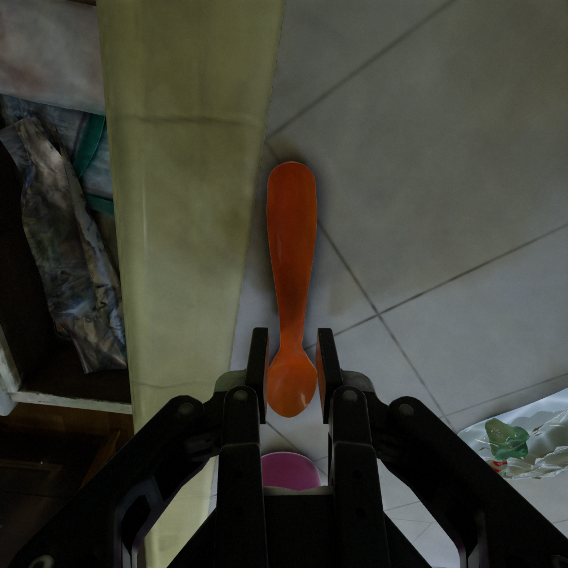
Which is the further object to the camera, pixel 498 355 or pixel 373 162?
pixel 498 355

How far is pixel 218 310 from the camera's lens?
0.18 meters

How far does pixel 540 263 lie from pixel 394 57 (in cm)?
12.1

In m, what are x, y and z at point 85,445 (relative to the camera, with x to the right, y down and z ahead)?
(-0.967, 0.786, 1.572)

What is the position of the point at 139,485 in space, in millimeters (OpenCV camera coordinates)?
(-41, 57, 91)

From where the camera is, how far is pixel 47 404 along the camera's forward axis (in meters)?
0.40

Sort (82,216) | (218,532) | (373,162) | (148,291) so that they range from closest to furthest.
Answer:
(218,532)
(373,162)
(148,291)
(82,216)

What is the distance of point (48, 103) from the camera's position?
10.68 inches

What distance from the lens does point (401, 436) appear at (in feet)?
0.35

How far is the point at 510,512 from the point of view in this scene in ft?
0.27

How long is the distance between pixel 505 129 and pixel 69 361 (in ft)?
1.69

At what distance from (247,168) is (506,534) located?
0.14 m

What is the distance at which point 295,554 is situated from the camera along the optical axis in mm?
76

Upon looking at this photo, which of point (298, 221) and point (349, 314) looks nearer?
point (298, 221)

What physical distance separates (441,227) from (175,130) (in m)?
0.12

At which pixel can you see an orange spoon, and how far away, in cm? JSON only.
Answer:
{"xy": [285, 218], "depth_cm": 14.1}

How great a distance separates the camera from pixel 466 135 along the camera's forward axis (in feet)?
0.43

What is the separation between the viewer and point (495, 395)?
8.40 inches
